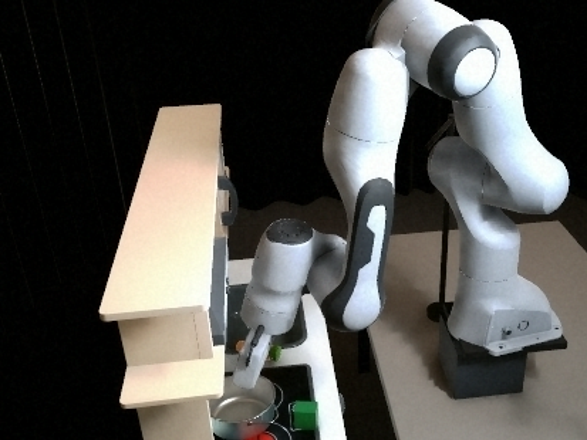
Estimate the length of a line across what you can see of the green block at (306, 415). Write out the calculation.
Physical size: about 4.6 cm
Edge pixels: (306, 402), (306, 430)
Apparent size = 430 - 402 = 28 px
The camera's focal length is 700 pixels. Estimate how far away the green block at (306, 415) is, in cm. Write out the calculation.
Depth = focal length * physical size / apparent size = 700 * 4.6 / 28 = 115.0 cm
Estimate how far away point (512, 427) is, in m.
1.327
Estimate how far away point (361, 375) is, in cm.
212.4
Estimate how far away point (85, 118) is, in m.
2.616
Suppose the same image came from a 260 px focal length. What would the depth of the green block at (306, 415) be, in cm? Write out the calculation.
Depth = focal length * physical size / apparent size = 260 * 4.6 / 28 = 42.7 cm
